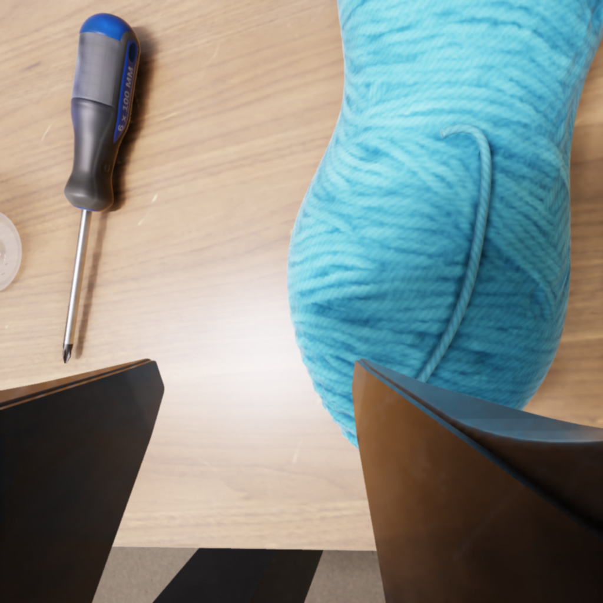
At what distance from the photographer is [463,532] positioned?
42 millimetres

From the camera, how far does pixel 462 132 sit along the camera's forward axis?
15.1cm

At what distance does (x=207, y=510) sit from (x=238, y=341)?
109mm

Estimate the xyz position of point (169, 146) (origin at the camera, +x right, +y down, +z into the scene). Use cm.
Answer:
(-8.3, -9.8, 27.8)

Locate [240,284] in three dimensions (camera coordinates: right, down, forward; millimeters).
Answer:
(-37, -11, 268)

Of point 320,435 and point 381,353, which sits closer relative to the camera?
point 381,353

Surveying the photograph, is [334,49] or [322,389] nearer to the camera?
[322,389]

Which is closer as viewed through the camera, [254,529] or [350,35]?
[350,35]

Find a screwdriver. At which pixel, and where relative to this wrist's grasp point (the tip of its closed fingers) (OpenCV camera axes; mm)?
[111,36], offset (-97, -168, 140)

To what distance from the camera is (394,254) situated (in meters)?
0.151

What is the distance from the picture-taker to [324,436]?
257 millimetres

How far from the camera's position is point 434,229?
0.148 m

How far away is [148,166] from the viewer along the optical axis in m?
0.283

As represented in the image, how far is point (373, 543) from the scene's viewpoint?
0.824 feet

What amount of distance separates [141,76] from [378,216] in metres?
0.214

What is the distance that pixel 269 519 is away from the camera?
26.7cm

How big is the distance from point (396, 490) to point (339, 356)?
0.101 metres

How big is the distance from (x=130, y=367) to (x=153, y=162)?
22.2 cm
